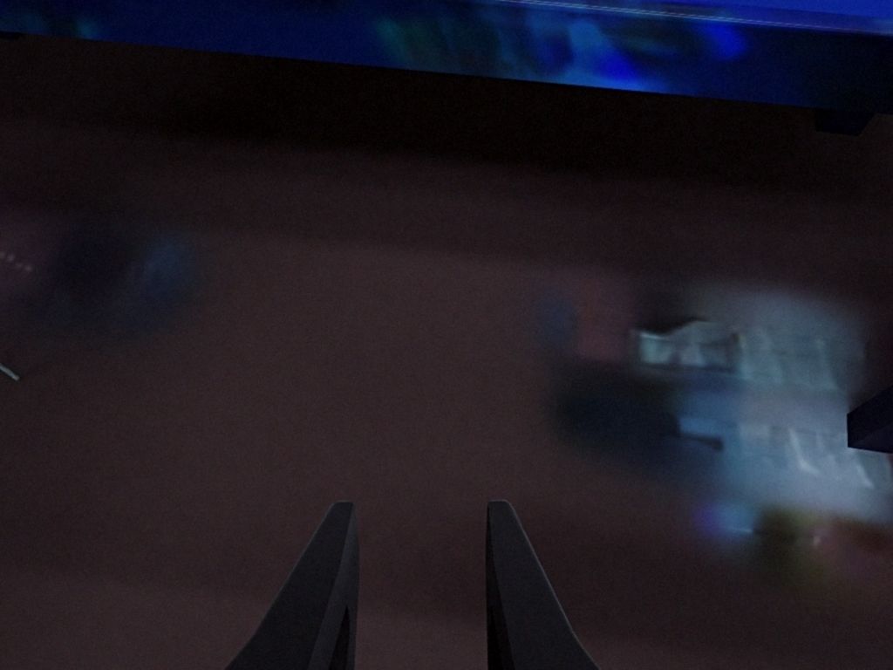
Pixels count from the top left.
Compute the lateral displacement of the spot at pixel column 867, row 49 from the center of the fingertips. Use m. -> right by 0.225
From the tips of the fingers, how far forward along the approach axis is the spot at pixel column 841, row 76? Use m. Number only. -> 0.367
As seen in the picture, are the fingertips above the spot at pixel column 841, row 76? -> no
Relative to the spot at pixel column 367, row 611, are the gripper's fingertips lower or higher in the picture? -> higher
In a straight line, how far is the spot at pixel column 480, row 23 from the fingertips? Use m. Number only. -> 0.382
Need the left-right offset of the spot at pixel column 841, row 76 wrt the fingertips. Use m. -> right by 0.221
